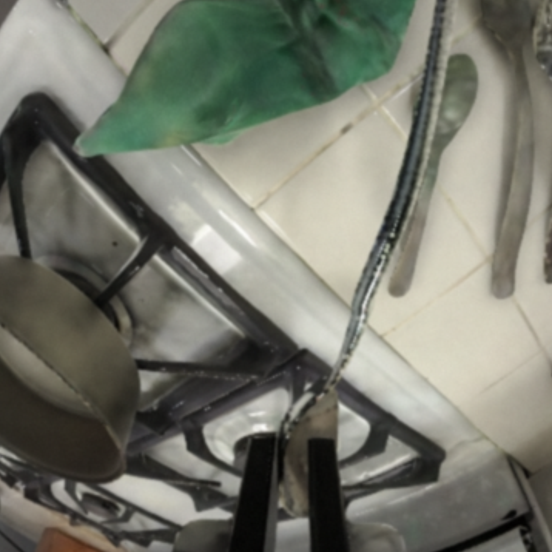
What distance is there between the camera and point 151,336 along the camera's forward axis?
11.01 inches

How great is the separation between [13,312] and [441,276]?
22.4cm

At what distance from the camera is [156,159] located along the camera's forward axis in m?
0.18

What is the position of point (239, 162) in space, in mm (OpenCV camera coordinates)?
(-18, -54, 169)

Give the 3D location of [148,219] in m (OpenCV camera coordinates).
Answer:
(-0.071, -0.029, 0.194)

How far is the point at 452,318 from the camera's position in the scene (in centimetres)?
21.0

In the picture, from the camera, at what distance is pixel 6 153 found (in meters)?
0.15

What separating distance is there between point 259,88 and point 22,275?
157 millimetres

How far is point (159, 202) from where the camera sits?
0.19 meters

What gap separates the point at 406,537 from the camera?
1.105ft

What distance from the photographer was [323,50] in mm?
127

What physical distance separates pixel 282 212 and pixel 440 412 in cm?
22.2

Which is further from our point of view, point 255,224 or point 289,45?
point 255,224

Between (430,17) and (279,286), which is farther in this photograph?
(279,286)

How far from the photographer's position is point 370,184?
0.557 ft

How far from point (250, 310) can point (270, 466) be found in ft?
0.47

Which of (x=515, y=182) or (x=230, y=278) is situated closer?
(x=515, y=182)
